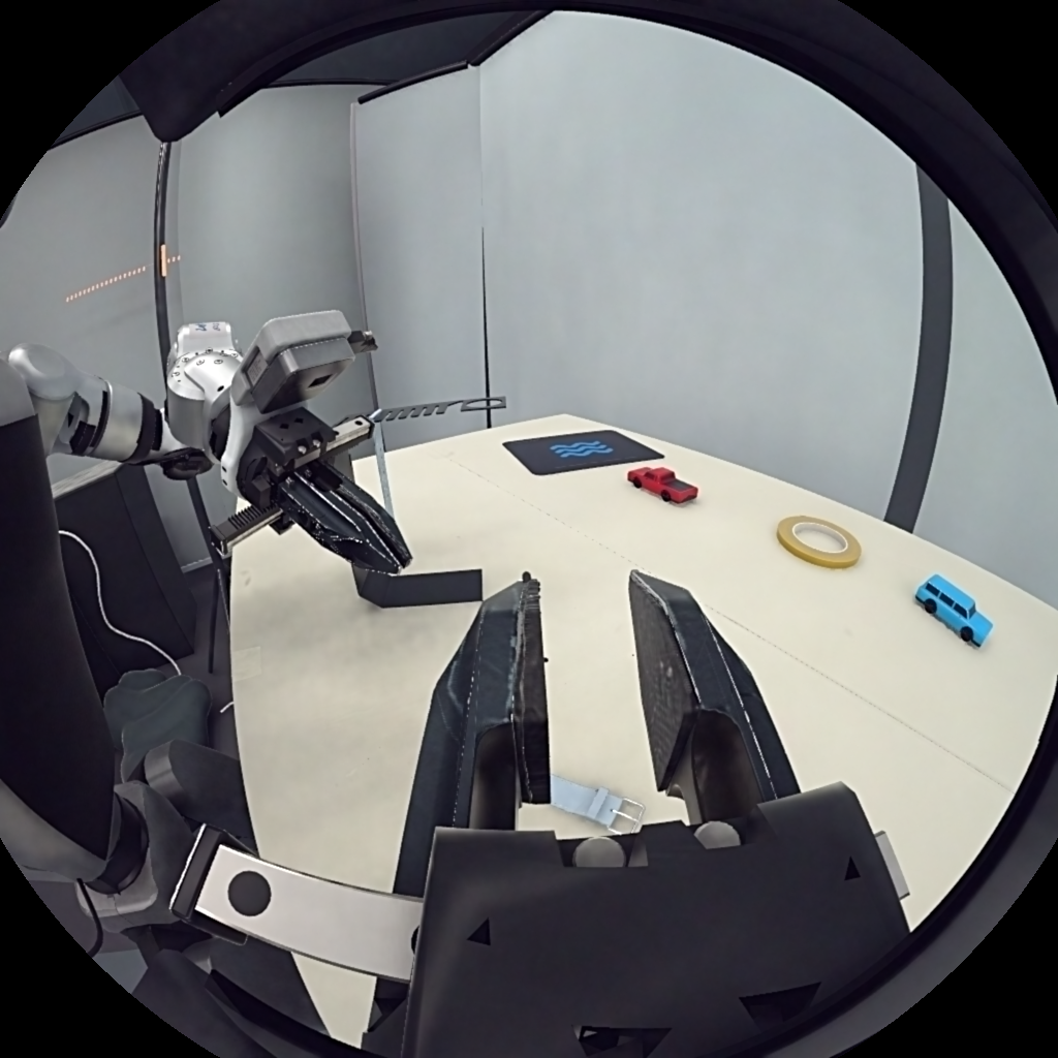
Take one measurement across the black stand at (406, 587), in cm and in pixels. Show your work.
Actual size ≈ 12.1 cm
Edges: (355, 585), (482, 590)
Size in pixels = sqrt((482 - 355)^2 + (590 - 585)^2) = 127 px
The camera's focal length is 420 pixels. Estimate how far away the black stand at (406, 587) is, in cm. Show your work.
Depth = focal length * actual size / size in pixels = 420 * 12.1 / 127 = 40.0 cm
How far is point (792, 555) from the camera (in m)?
0.43
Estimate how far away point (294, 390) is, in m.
0.17
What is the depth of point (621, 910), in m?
0.02
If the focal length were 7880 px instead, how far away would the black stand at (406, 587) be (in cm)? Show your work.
Depth = focal length * actual size / size in pixels = 7880 * 12.1 / 127 = 750.8 cm
